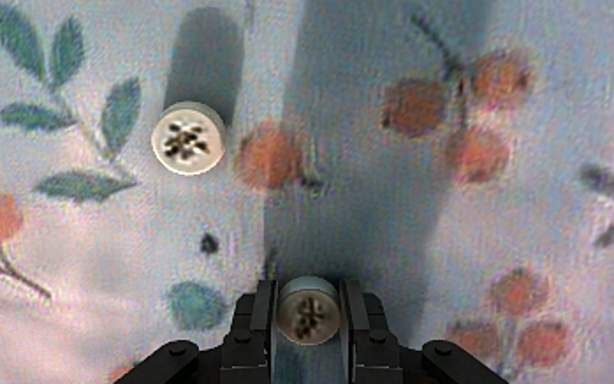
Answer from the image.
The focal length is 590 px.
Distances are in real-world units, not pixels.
Operator: From the spot at pixel (21, 51), how far is the spot at pixel (424, 199)? No need to be exact.
Robot: 15 centimeters
Operator: Could you tell me how far apart the spot at pixel (280, 236) and the spot at pixel (227, 6) really are? No need to be exact.
Robot: 8 centimeters
Operator: What's the distance from my viewpoint to the spot at pixel (482, 131)? No need to be exact.
Robot: 21 centimeters
Operator: What's the range from the camera to the spot at pixel (424, 199)? No need to be exact.
Robot: 22 centimeters
Operator: How far is the spot at pixel (34, 258) from where the picture was taken? No need to be exact.
Robot: 22 centimeters
Operator: Is the spot at pixel (280, 236) less than 15 centimeters out from the lens?
Robot: no
Operator: Work out how far the spot at pixel (21, 51) is from the camera's viewpoint. No need to be exact.
Robot: 20 centimeters
